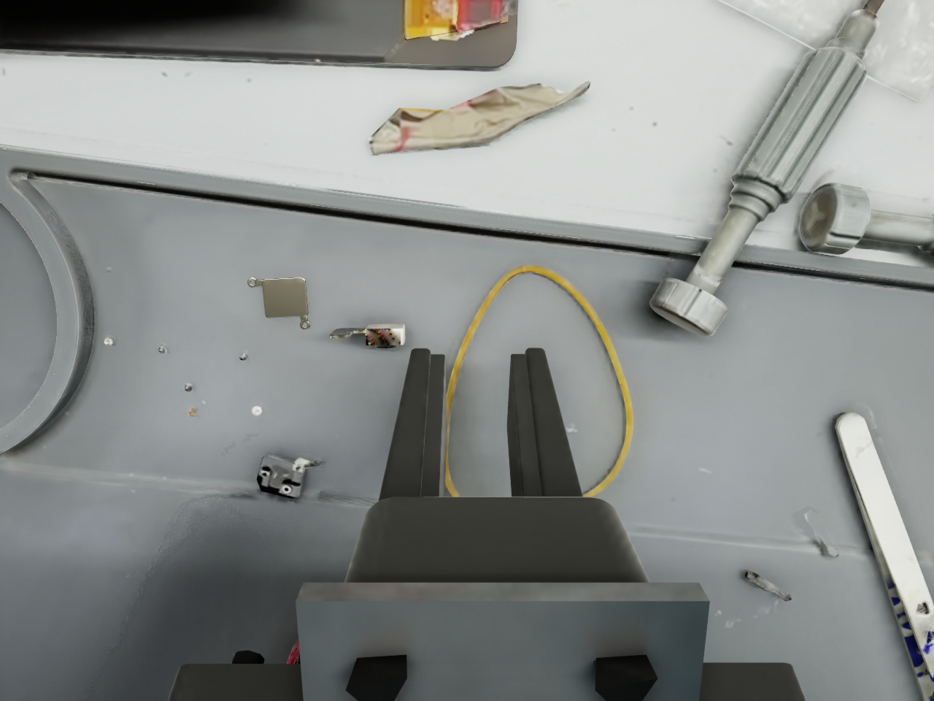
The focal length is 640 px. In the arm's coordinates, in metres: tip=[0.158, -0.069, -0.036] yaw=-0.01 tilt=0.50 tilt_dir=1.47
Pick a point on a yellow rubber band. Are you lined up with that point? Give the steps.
Yellow rubber band: pixel (555, 277)
Going straight down, the gripper lands at: (469, 361)
Error right in the image ≈ 0.023 m
Error up in the image ≈ 0.023 m
Image right, in the arm's axes = (cos(yaw), sin(yaw)) = (cos(-0.01), sin(-0.01)) = (1.000, -0.010)
Image up, in the arm's axes = (-sin(yaw), cos(yaw)) = (0.010, 1.000)
Move = error right × image right + error up × image up = 0.023 × (1.000, -0.010) + 0.023 × (0.010, 1.000) = (0.023, 0.023) m
Goal = tip + move = (0.158, -0.069) + (0.023, 0.023) = (0.181, -0.046) m
Length of the move = √(0.023² + 0.023²) = 0.033 m
Lined up (within 0.02 m)? 0.033 ≥ 0.02, so no
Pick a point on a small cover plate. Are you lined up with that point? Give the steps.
Small cover plate: pixel (289, 303)
Going straight down, the gripper lands at: (469, 361)
Error right in the image ≈ -0.048 m
Error up in the image ≈ 0.017 m
Image right, in the arm's axes = (cos(yaw), sin(yaw)) = (cos(-0.01), sin(-0.01)) = (1.000, -0.010)
Image up, in the arm's axes = (-sin(yaw), cos(yaw)) = (0.010, 1.000)
Move = error right × image right + error up × image up = -0.048 × (1.000, -0.010) + 0.017 × (0.010, 1.000) = (-0.048, 0.017) m
Goal = tip + move = (0.158, -0.069) + (-0.048, 0.017) = (0.110, -0.052) m
Length of the move = √((-0.048)² + 0.017²) = 0.051 m
Lined up (within 0.02 m)? 0.051 ≥ 0.02, so no
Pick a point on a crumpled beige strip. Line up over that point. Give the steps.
Crumpled beige strip: pixel (416, 135)
Going straight down, the gripper lands at: (469, 361)
Error right in the image ≈ -0.014 m
Error up in the image ≈ 0.060 m
Image right, in the arm's axes = (cos(yaw), sin(yaw)) = (cos(-0.01), sin(-0.01)) = (1.000, -0.010)
Image up, in the arm's axes = (-sin(yaw), cos(yaw)) = (0.010, 1.000)
Move = error right × image right + error up × image up = -0.014 × (1.000, -0.010) + 0.060 × (0.010, 1.000) = (-0.013, 0.060) m
Goal = tip + move = (0.158, -0.069) + (-0.013, 0.060) = (0.145, -0.009) m
Length of the move = √((-0.013)² + 0.060²) = 0.061 m
Already lined up (within 0.02 m)? 0.061 ≥ 0.02, so no
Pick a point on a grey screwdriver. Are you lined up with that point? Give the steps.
Grey screwdriver: pixel (840, 215)
Going straight down, the gripper lands at: (469, 361)
Error right in the image ≈ 0.092 m
Error up in the image ≈ 0.039 m
Image right, in the arm's axes = (cos(yaw), sin(yaw)) = (cos(-0.01), sin(-0.01)) = (1.000, -0.010)
Image up, in the arm's axes = (-sin(yaw), cos(yaw)) = (0.010, 1.000)
Move = error right × image right + error up × image up = 0.092 × (1.000, -0.010) + 0.039 × (0.010, 1.000) = (0.092, 0.038) m
Goal = tip + move = (0.158, -0.069) + (0.092, 0.038) = (0.250, -0.031) m
Length of the move = √(0.092² + 0.038²) = 0.100 m
Lined up (within 0.02 m)? 0.100 ≥ 0.02, so no
